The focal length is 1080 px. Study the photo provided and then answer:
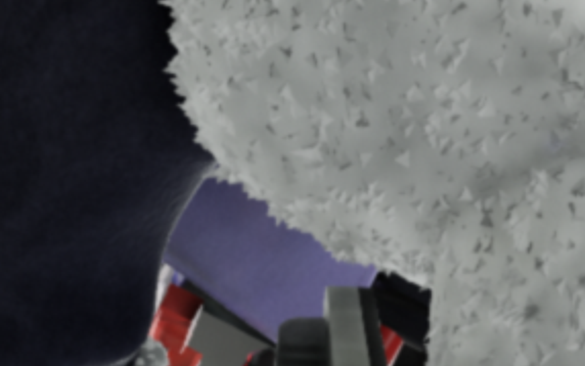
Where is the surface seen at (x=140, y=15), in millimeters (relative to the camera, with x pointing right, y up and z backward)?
(-24, 26, -169)

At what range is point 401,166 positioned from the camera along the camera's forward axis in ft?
0.469

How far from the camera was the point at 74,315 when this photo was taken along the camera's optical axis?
0.675 feet

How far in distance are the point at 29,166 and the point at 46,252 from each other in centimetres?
2.0

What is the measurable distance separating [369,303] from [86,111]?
0.057 m

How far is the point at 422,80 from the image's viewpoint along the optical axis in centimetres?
13.7

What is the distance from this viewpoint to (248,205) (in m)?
1.915

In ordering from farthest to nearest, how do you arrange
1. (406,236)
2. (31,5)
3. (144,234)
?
(144,234) → (31,5) → (406,236)

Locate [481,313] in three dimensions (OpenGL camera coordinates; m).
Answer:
(0.023, -0.016, -0.133)

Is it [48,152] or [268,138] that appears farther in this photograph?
[48,152]

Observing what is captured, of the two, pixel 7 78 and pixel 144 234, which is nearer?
pixel 7 78

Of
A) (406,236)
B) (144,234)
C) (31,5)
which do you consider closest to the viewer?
(406,236)

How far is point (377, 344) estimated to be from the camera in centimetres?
14.3

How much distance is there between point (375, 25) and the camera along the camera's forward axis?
137 millimetres

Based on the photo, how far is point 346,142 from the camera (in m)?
0.146

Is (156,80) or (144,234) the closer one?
(156,80)

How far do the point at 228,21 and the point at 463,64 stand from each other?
1.37 inches

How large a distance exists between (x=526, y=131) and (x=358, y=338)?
0.035 meters

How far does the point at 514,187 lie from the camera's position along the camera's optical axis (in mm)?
136

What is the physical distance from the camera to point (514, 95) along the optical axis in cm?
13.2

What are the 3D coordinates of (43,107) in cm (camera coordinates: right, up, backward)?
(-4.1, 1.2, -17.7)
